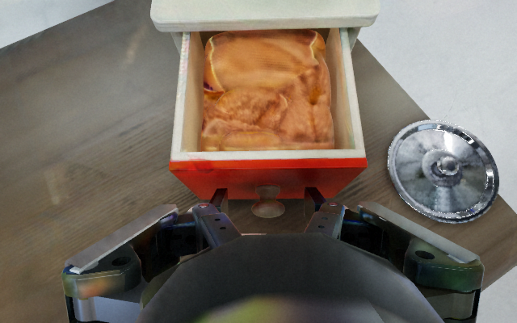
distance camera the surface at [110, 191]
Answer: 255 mm.
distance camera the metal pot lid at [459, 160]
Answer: 255 mm.
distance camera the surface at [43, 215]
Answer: 249 mm.
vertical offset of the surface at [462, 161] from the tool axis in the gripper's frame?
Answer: Up by 14 mm.
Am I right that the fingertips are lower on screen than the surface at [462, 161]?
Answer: Yes.
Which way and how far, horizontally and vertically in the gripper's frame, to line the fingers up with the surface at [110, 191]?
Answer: Left by 140 mm, down by 12 mm.
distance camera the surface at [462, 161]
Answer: 255 mm.
